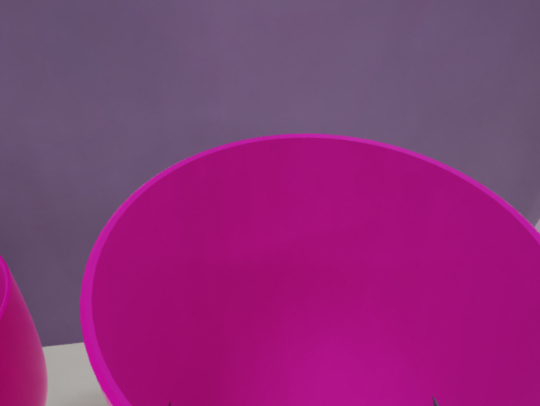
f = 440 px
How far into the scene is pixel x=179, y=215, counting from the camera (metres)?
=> 0.10 metres from the camera.
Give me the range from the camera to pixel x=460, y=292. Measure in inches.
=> Estimated at 4 inches.
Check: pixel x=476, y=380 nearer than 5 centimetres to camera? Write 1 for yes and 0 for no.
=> 0
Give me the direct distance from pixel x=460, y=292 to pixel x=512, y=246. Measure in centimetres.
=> Straight line: 2 centimetres.
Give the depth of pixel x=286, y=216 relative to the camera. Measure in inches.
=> It's 5 inches away.
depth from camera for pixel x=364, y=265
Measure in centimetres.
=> I'd say 13 centimetres.
